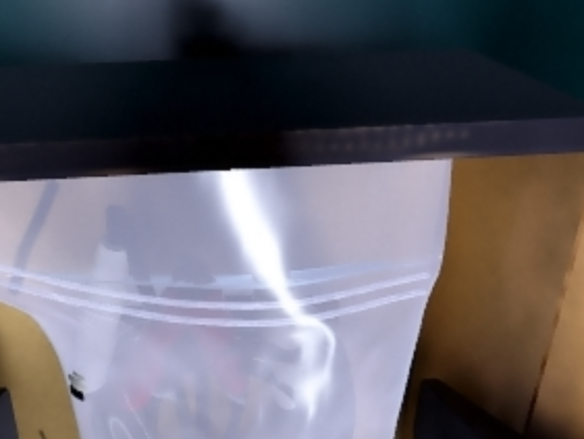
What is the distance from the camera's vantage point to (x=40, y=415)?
118mm

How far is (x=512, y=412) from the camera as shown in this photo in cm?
9.6

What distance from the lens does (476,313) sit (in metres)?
0.104

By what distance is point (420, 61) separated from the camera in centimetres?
9.4

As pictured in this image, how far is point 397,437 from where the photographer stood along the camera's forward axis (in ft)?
0.461

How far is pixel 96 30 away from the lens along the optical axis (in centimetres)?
9.8

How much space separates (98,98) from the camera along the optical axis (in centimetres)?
7.3

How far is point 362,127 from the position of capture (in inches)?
2.61

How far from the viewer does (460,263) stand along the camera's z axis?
0.354ft
